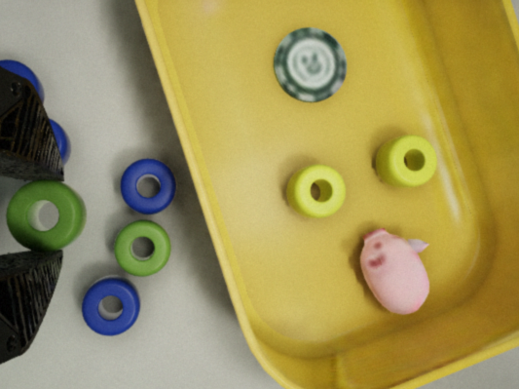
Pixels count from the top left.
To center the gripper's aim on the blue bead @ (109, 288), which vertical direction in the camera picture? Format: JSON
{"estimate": "down"}

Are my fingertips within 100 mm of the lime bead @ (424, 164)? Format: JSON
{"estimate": false}

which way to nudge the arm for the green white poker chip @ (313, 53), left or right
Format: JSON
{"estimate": "right"}

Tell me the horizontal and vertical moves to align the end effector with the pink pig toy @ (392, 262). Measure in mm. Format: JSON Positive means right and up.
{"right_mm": 147, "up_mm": -23}

